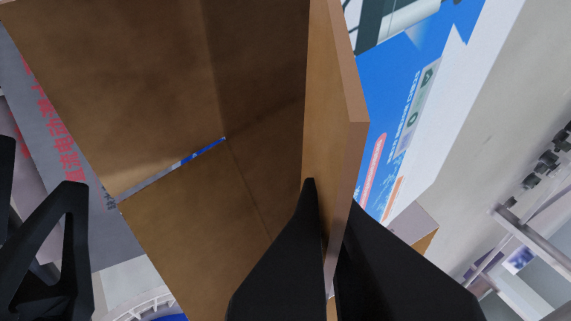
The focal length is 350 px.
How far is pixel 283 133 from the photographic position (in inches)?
14.94

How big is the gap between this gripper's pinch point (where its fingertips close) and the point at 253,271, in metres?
0.070

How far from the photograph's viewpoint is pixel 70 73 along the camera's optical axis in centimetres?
21.3

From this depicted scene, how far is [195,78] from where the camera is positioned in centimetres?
27.7

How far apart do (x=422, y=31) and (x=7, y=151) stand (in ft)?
0.888

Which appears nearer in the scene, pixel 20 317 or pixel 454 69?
pixel 20 317

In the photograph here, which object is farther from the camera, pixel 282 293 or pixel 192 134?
pixel 192 134

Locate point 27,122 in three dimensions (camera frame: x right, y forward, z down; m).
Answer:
(-0.199, 0.271, -0.030)

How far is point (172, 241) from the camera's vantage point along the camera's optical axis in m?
0.316

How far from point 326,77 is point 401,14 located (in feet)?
0.446

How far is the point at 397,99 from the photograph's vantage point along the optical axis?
0.881 ft

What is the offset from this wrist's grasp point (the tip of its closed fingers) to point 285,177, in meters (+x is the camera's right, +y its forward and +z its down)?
(-0.015, 0.245, 0.007)

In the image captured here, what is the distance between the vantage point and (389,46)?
0.701 feet

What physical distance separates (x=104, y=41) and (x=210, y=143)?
0.441 feet

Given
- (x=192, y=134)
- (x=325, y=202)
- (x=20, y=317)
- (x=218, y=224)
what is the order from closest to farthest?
(x=325, y=202) < (x=20, y=317) < (x=192, y=134) < (x=218, y=224)

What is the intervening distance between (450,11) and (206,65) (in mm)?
182

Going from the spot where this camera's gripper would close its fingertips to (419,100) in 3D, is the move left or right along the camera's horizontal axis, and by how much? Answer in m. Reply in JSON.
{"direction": "right", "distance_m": 0.102}

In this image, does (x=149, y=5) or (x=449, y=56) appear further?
(x=449, y=56)

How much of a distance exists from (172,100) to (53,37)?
0.091 m

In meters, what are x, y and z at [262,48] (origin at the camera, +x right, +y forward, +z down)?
(-0.021, 0.307, -0.098)

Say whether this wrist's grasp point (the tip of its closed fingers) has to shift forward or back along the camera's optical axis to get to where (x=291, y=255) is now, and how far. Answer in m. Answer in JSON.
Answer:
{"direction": "back", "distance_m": 0.059}

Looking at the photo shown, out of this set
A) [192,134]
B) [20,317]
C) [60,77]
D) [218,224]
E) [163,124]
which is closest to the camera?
[20,317]

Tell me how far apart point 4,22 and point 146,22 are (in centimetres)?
7.4

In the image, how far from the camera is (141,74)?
0.245 metres

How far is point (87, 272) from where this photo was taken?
19.4 cm

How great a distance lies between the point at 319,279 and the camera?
76 mm

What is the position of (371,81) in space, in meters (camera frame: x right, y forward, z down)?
(0.055, 0.224, -0.051)
